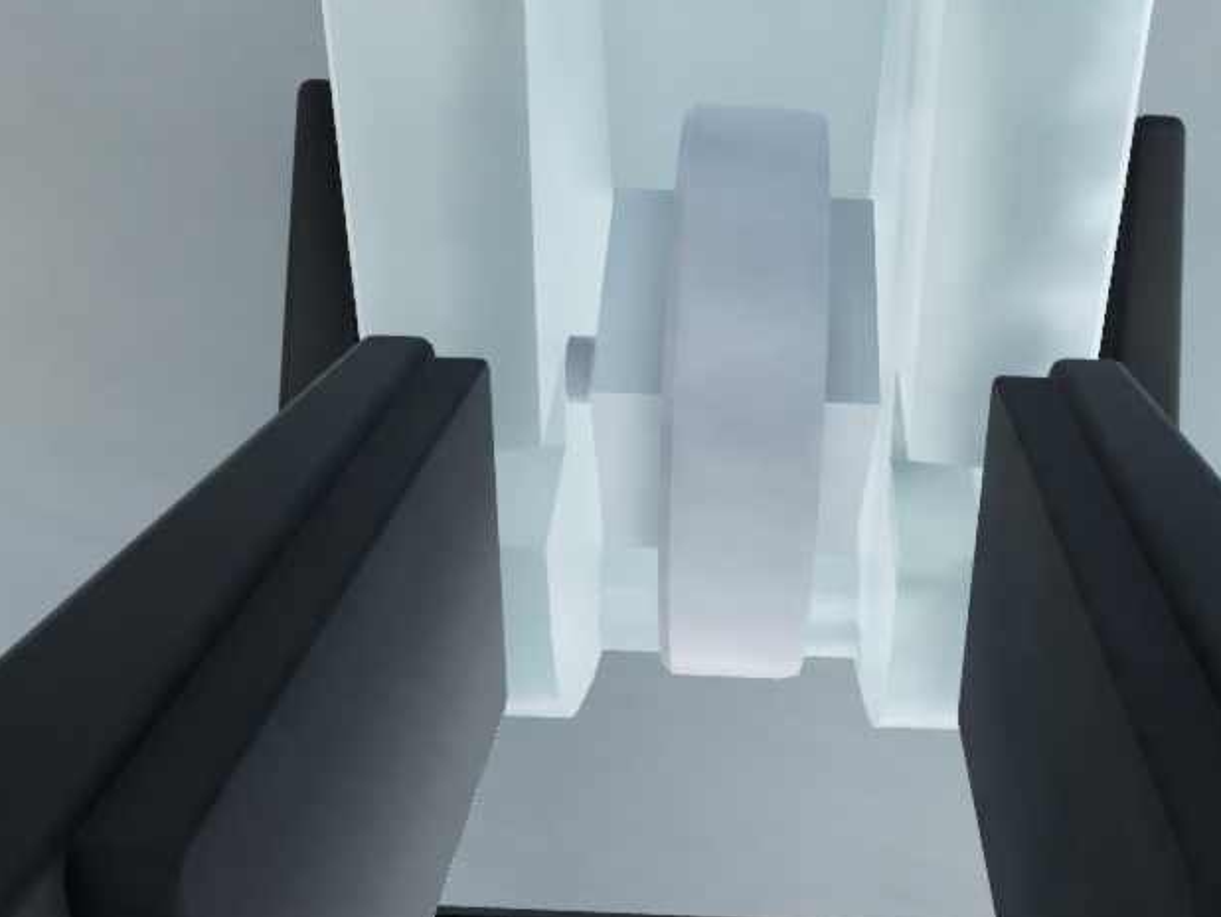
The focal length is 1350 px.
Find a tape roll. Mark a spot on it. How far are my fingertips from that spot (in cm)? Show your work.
Where the fingertips would meet: pixel (736, 546), depth ≈ 7.7 cm
Tape roll: pixel (771, 265), depth ≈ 7.7 cm
Forward = object depth − fingertip depth = 7.7 − 7.7 = 0.0 cm
Right of the fingertips ≈ 0.2 cm
Down from the fingertips ≈ -1.6 cm
Straight-line distance = √(forward² + right² + down²) = √(0.0² + 0.2² + (-1.6)²) = 1.6 cm
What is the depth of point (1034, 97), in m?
0.076
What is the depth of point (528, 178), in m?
0.079
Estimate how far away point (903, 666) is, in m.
0.093
